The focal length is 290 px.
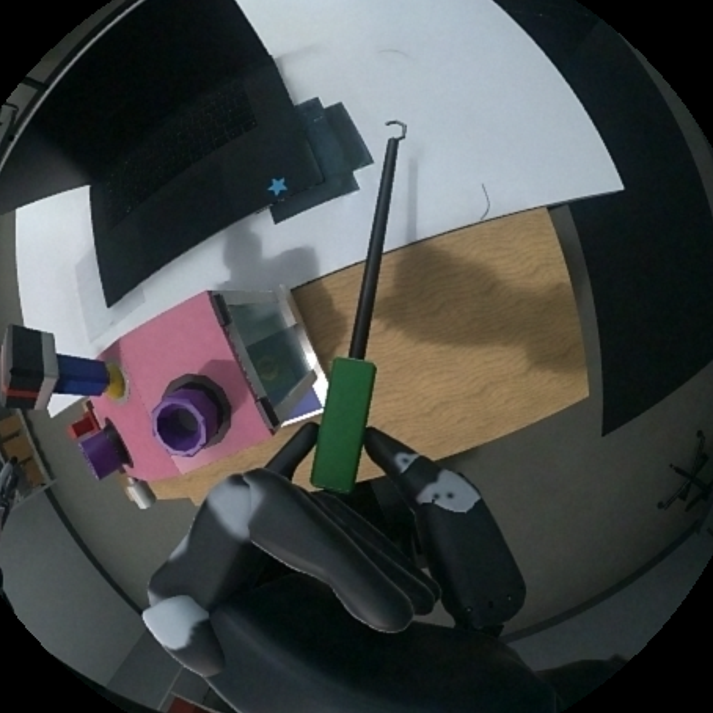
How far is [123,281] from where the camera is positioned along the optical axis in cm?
31.3

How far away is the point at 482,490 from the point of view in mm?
1151

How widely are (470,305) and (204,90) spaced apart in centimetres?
46.9

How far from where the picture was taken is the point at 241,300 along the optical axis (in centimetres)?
20.5

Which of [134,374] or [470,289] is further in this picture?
[470,289]

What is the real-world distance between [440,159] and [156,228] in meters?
0.366

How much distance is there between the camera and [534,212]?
26.7cm

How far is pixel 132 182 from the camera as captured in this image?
281mm

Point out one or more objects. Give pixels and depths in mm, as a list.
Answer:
- hook [341, 399]: 123 mm
- hollow tube [189, 413]: 173 mm
- laptop [186, 101]: 251 mm
- house-shaped box [187, 344]: 162 mm

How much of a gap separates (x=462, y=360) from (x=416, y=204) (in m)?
0.179

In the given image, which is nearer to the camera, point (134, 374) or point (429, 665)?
point (429, 665)

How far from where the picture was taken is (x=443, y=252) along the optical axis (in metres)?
0.289

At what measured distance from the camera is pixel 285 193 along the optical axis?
27.6 cm

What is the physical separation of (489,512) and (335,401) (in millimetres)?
79

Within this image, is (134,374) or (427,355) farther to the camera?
(427,355)

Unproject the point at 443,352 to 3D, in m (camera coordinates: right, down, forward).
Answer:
(0.096, -0.004, 0.311)

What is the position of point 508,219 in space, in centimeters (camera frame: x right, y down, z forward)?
(17.4, -15.4, 27.3)

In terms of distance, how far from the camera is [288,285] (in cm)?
31.1
